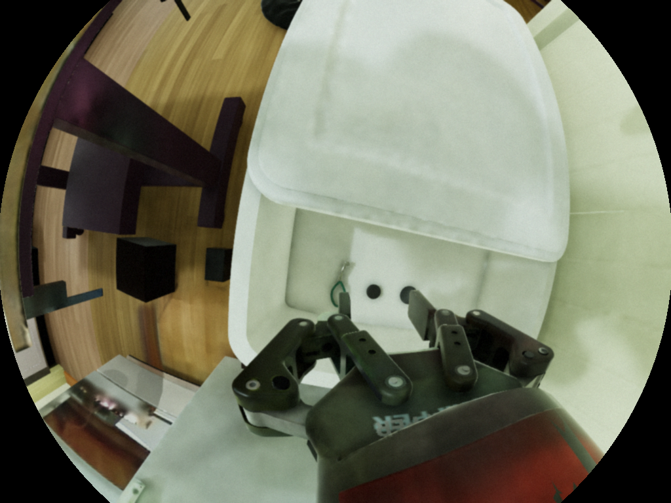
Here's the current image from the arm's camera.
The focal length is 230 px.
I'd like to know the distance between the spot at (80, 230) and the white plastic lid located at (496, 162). 1.62m
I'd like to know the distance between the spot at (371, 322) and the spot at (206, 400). 0.54m
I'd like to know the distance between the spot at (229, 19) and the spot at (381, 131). 1.37m
